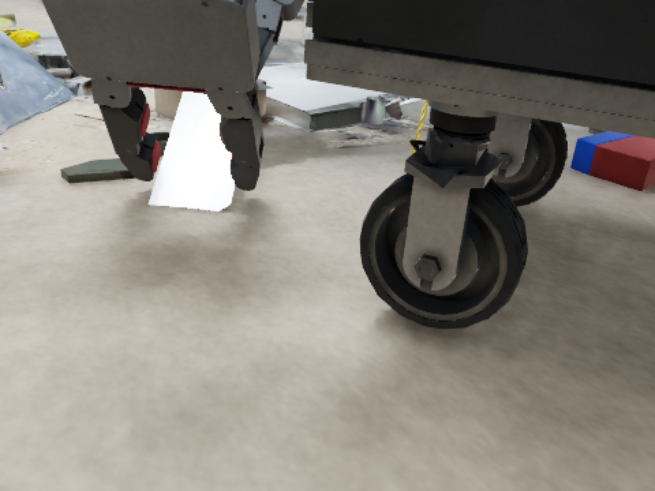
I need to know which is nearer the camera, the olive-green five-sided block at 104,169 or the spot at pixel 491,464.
the spot at pixel 491,464
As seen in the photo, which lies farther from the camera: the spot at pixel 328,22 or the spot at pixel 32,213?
the spot at pixel 32,213
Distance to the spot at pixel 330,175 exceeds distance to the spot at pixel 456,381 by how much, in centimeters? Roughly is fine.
about 42 cm
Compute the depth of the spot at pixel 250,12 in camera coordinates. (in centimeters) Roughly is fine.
about 58 cm
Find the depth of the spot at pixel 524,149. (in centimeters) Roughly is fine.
about 78 cm
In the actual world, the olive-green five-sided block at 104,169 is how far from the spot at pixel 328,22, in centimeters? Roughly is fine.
about 53 cm
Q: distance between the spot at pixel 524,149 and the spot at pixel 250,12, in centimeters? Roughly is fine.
about 37 cm
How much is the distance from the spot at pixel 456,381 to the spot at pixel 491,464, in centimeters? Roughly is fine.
about 9 cm
